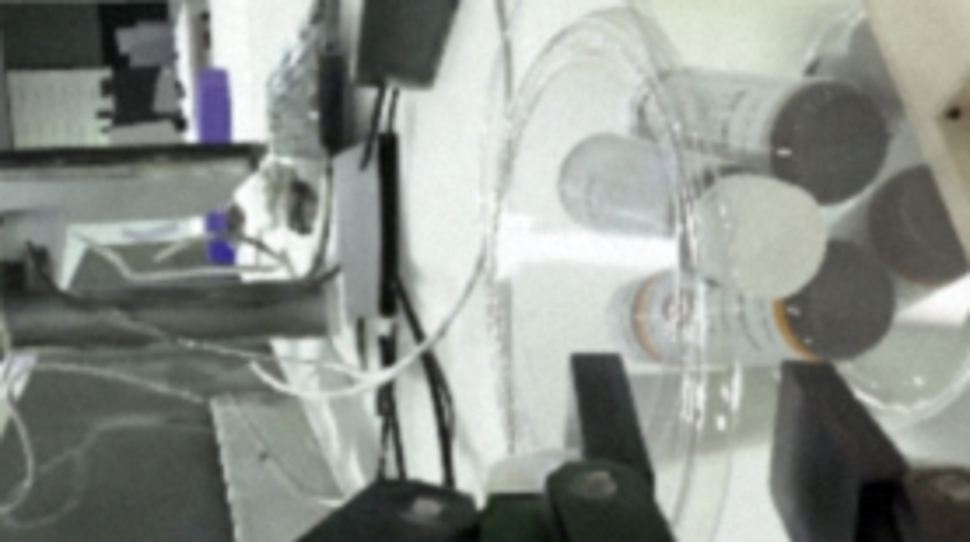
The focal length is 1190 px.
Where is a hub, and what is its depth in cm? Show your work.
Position in the image: (418, 19)
Edge pixels: (357, 9), (454, 21)
Span in the image = √((454 - 357)² + (21 - 9)²) = 98 px
True span ≈ 5.2 cm
Distance = focal length × true span / span in the image = 1190 × 5.2 / 98 = 63.1 cm
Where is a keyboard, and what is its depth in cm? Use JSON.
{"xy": [313, 36], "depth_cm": 106.3}
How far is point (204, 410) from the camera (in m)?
1.72
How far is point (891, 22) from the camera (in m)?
0.21
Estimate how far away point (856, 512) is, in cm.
13.5
